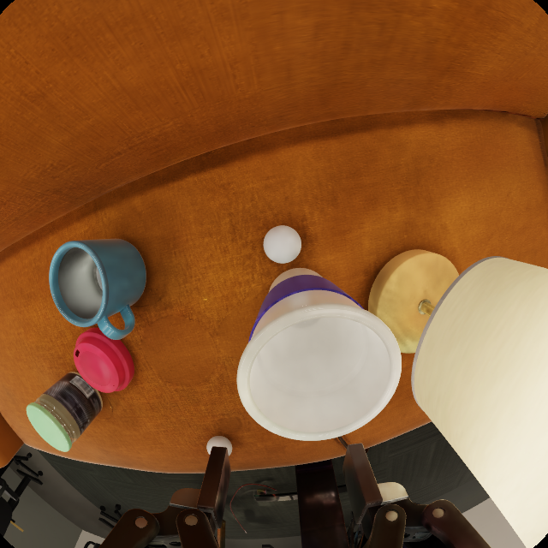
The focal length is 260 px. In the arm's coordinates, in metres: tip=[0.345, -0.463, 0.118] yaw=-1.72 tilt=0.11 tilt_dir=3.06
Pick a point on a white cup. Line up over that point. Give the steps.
White cup: pixel (337, 386)
Spot straight below the gripper: (279, 318)
Error right in the image: about 0.039 m
Error up in the image: about -0.006 m
Image right, in the arm's axes = (cos(yaw), sin(yaw)) = (cos(-1.72), sin(-1.72)) = (-0.149, -0.989)
Image up, in the arm's axes = (-sin(yaw), cos(yaw)) = (0.989, -0.149)
Move = error right * image right + error up * image up = 0.039 * (-0.149, -0.989) + (-0.006) * (0.989, -0.149) = (-0.012, -0.038) m
Target = tip + move = (0.345, -0.463) + (-0.012, -0.038) = (0.333, -0.501) m
Length of the move = sqrt((-0.012)^2 + (-0.038)^2) = 0.040 m
Lined up already (within 0.02 m)? 0.040 >= 0.02, so no
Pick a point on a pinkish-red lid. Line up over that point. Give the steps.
Pinkish-red lid: pixel (109, 362)
Spot straight below the gripper: (279, 318)
Error right in the image: about -0.210 m
Error up in the image: about -0.059 m
Image right, in the arm's axes = (cos(yaw), sin(yaw)) = (cos(-1.72), sin(-1.72)) = (-0.149, -0.989)
Image up, in the arm's axes = (-sin(yaw), cos(yaw)) = (0.989, -0.149)
Move = error right * image right + error up * image up = -0.210 * (-0.149, -0.989) + (-0.059) * (0.989, -0.149) = (-0.027, 0.216) m
Target = tip + move = (0.345, -0.463) + (-0.027, 0.216) = (0.318, -0.247) m
Length of the move = sqrt((-0.027)^2 + 0.216^2) = 0.218 m
Lined up already (within 0.02 m)? 0.218 >= 0.02, so no
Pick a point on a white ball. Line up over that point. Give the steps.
White ball: pixel (283, 237)
Spot straight below the gripper: (279, 318)
Error right in the image: about 0.003 m
Error up in the image: about 0.087 m
Image right, in the arm's axes = (cos(yaw), sin(yaw)) = (cos(-1.72), sin(-1.72)) = (-0.149, -0.989)
Image up, in the arm's axes = (-sin(yaw), cos(yaw)) = (0.989, -0.149)
Move = error right * image right + error up * image up = 0.003 * (-0.149, -0.989) + 0.087 * (0.989, -0.149) = (0.086, -0.016) m
Target = tip + move = (0.345, -0.463) + (0.086, -0.016) = (0.431, -0.479) m
Length of the move = sqrt(0.086^2 + (-0.016)^2) = 0.087 m
Lined up already (within 0.02 m)? 0.087 >= 0.02, so no
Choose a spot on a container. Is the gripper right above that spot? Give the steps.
Container: pixel (70, 401)
Spot straight below the gripper: (279, 318)
Error right in the image: about -0.290 m
Error up in the image: about -0.120 m
Image right, in the arm's axes = (cos(yaw), sin(yaw)) = (cos(-1.72), sin(-1.72)) = (-0.149, -0.989)
Image up, in the arm's axes = (-sin(yaw), cos(yaw)) = (0.989, -0.149)
Move = error right * image right + error up * image up = -0.290 * (-0.149, -0.989) + (-0.120) * (0.989, -0.149) = (-0.075, 0.305) m
Target = tip + move = (0.345, -0.463) + (-0.075, 0.305) = (0.270, -0.158) m
Length of the move = sqrt((-0.075)^2 + 0.305^2) = 0.314 m
Lined up (within 0.02 m)? 0.314 >= 0.02, so no
